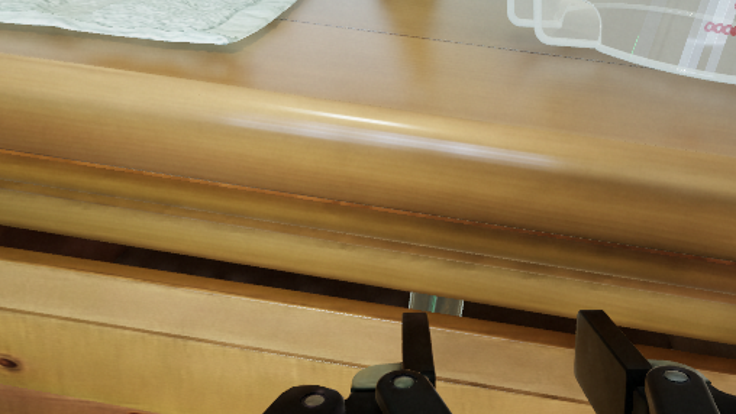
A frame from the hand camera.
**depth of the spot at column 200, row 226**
26.7 cm.

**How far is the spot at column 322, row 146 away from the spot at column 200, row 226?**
11.3 cm.

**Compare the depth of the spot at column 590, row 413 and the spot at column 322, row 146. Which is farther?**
The spot at column 590, row 413.

